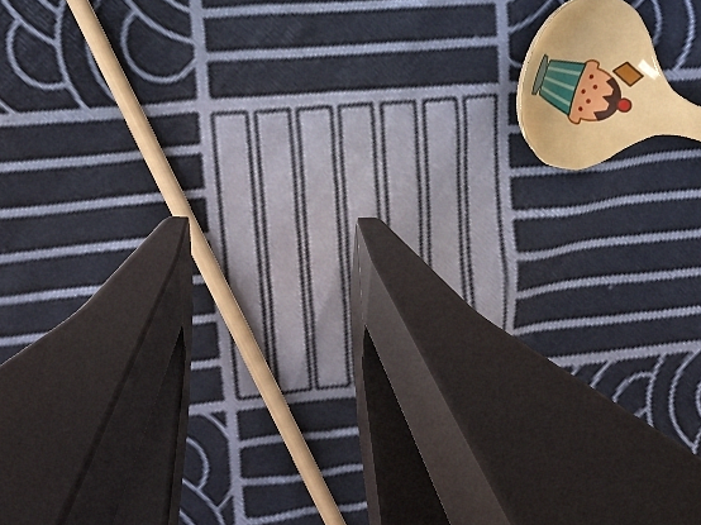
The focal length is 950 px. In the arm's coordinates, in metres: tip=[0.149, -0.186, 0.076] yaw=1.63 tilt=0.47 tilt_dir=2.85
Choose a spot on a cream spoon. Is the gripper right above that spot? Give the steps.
Cream spoon: pixel (599, 94)
Where the gripper would land: (188, 144)
Error right in the image ≈ 0.104 m
Error up in the image ≈ 0.012 m
Image right, in the arm's axes = (cos(yaw), sin(yaw)) = (cos(1.63), sin(1.63)) = (-0.059, 0.998)
Image up, in the arm's axes = (-sin(yaw), cos(yaw)) = (-0.998, -0.059)
Move = error right × image right + error up × image up = 0.104 × (-0.059, 0.998) + 0.012 × (-0.998, -0.059) = (-0.018, 0.103) m
Target = tip + move = (0.149, -0.186) + (-0.018, 0.103) = (0.131, -0.083) m
Distance to move = √((-0.018)² + 0.103²) = 0.105 m
Lined up (within 0.02 m)? 0.105 ≥ 0.02, so no
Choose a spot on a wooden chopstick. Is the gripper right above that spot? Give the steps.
Wooden chopstick: pixel (215, 273)
Where the gripper would land: (188, 144)
Error right in the image ≈ 0.005 m
Error up in the image ≈ -0.031 m
Image right, in the arm's axes = (cos(yaw), sin(yaw)) = (cos(1.63), sin(1.63)) = (-0.059, 0.998)
Image up, in the arm's axes = (-sin(yaw), cos(yaw)) = (-0.998, -0.059)
Move = error right × image right + error up × image up = 0.005 × (-0.059, 0.998) + (-0.031) × (-0.998, -0.059) = (0.031, 0.007) m
Target = tip + move = (0.149, -0.186) + (0.031, 0.007) = (0.180, -0.179) m
Distance to move = √(0.031² + 0.007²) = 0.032 m
Lined up (within 0.02 m)? 0.032 ≥ 0.02, so no
